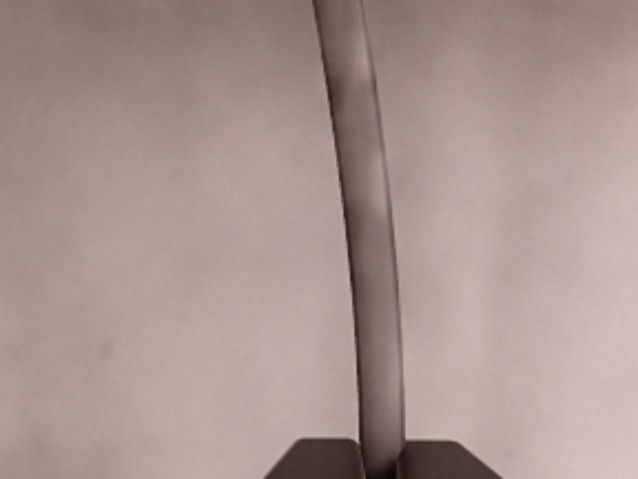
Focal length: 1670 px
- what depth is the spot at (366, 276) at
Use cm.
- 9.8 centimetres.
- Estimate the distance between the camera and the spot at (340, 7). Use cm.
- 9.1 centimetres.
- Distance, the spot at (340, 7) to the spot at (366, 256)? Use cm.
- 1.5 centimetres.
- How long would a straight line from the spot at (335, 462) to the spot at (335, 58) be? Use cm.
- 2.4 centimetres.
